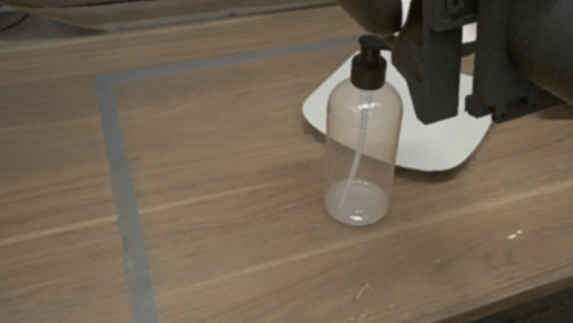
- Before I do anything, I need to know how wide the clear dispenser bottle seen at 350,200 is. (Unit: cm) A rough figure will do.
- About 7 centimetres.
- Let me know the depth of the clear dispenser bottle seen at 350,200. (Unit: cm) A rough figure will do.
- About 57 centimetres.
